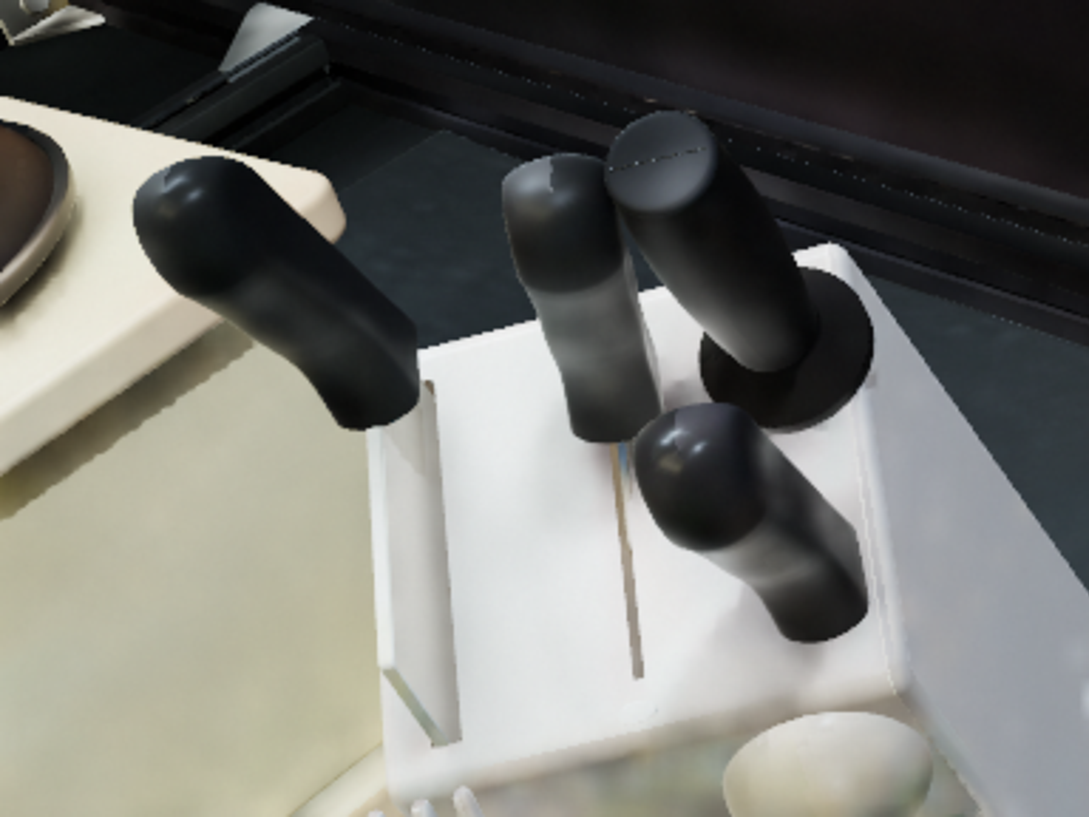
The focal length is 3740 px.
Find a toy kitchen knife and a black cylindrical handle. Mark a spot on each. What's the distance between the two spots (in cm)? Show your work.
Toy kitchen knife: at (588, 282), depth ≈ 44.5 cm
Black cylindrical handle: at (656, 165), depth ≈ 44.0 cm
Offset across the image ≈ 1.6 cm
Depth offset = 44.5 - 44.0 = 0.5 cm
Straight-line distance = √(offset across the image² + depth offset²) = √(1.6² + 0.5²) = 1.7 cm
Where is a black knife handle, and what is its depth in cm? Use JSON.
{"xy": [806, 571], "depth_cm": 45.1}
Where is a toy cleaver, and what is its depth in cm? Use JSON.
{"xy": [299, 304], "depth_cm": 45.6}
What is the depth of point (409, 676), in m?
0.466
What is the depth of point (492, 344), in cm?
50.0
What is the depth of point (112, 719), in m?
0.627
